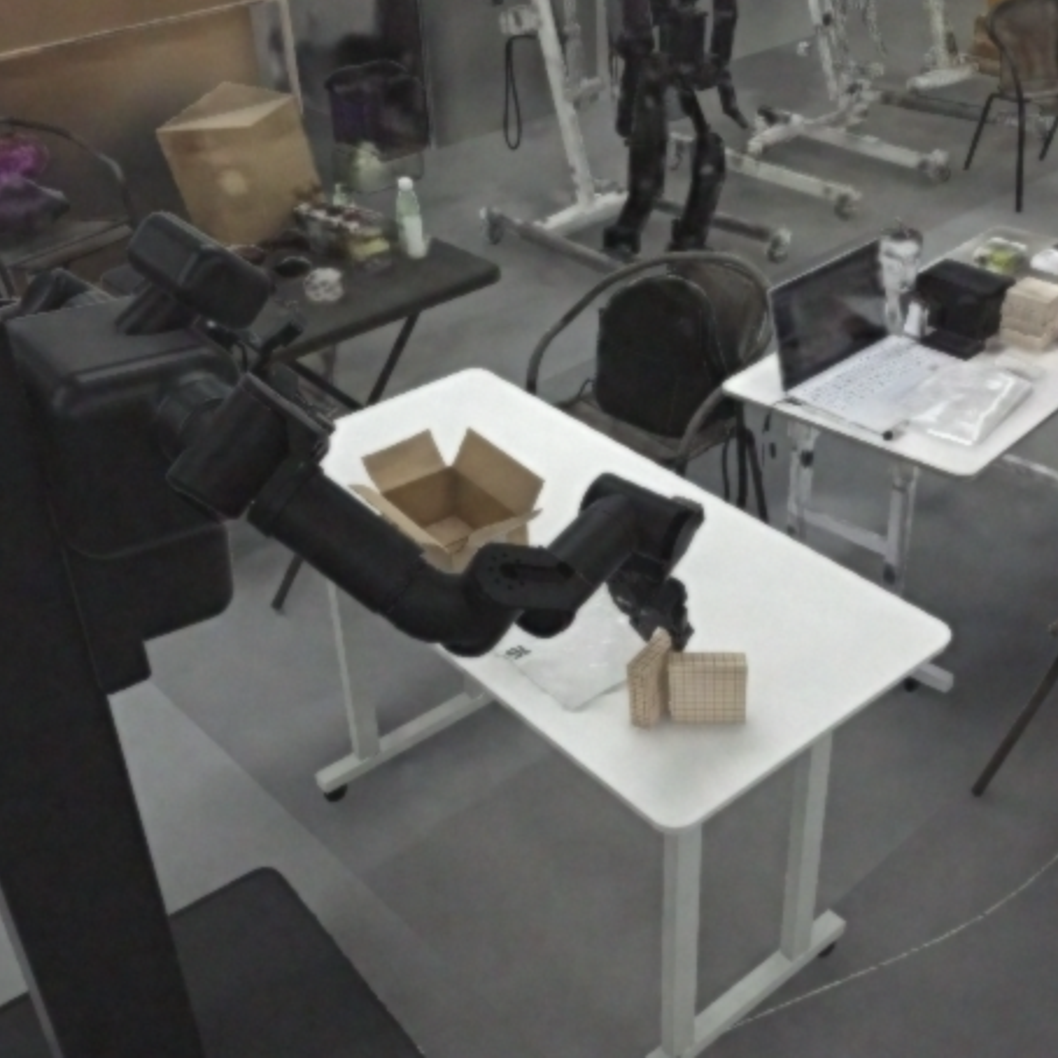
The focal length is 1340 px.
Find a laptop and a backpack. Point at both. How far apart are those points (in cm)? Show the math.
Laptop: at (854, 350), depth ≈ 296.5 cm
Backpack: at (635, 332), depth ≈ 319.4 cm
Gap across the image ≈ 48.5 cm
Depth gap = 319.4 - 296.5 = 22.9 cm
Total distance = √(gap across the image² + depth gap²) = √(48.5² + 22.9²) = 53.6 cm
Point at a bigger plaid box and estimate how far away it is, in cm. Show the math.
Location: (714, 683)
Edges: (668, 688), (745, 688)
Apparent size = 745 - 668 = 77 px
Real size ≈ 10.3 cm
Depth = focal length × real size / apparent size = 1340 × 10.3 / 77 = 179.2 cm
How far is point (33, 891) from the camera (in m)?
1.643
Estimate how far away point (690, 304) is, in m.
3.124
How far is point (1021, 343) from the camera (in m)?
3.009
